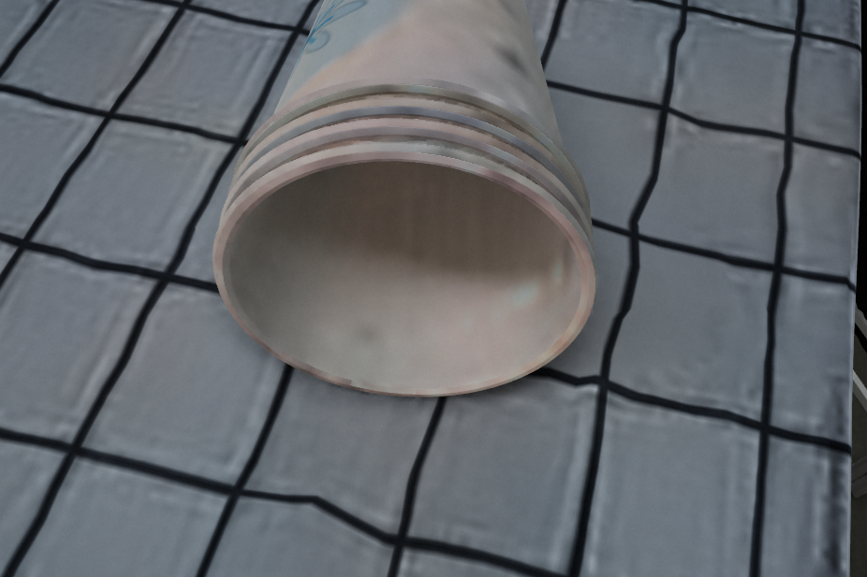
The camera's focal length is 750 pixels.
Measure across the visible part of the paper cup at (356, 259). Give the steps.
Physical span: about 7.0 cm
Opposite edges: (214, 241), (597, 292)
Span in the image = sqrt((597 - 214)^2 + (292 - 241)^2) = 386 px
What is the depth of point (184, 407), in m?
0.174
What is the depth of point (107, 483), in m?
0.165
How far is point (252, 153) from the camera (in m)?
0.132
